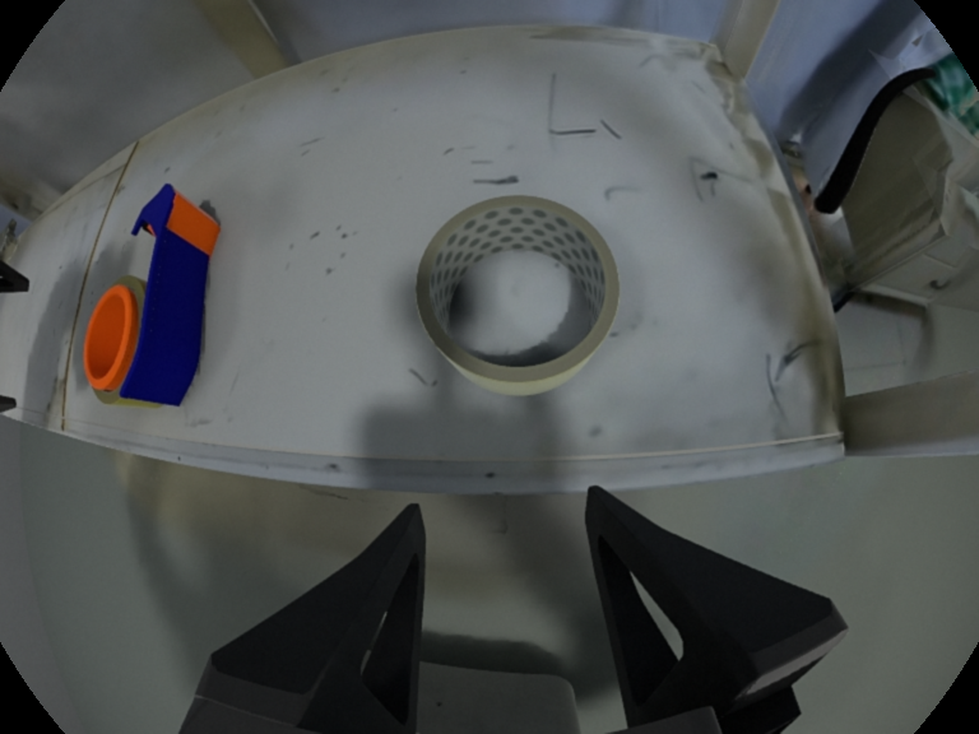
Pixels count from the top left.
The planar move that aligns the end effector with the metal rack post at 905,414 is 221 mm right and 11 mm up.
Using the gripper's own axes, the move from the fingertips to the spot at pixel 179,368 is 207 mm left, 3 mm up and 107 mm forward.
You point straight at the spot at pixel 162,196 after moving 232 mm left and 121 mm up.
Compared with the fingertips, the spot at pixel 896,419 sits off to the side by 222 mm right.
